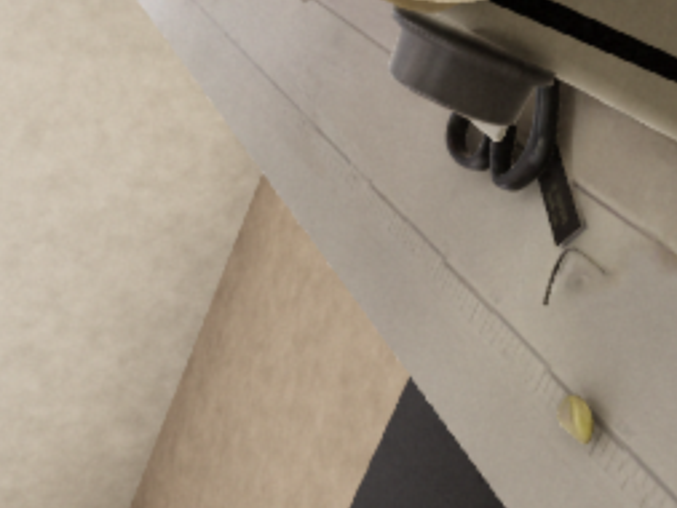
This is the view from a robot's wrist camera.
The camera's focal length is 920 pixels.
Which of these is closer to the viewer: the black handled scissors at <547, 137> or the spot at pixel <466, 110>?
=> the spot at pixel <466, 110>
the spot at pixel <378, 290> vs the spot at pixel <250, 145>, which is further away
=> the spot at pixel <250, 145>
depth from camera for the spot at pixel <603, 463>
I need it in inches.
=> about 13 inches
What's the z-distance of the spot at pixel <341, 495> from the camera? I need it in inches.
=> about 77 inches
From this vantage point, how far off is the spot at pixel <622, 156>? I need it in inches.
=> about 14 inches
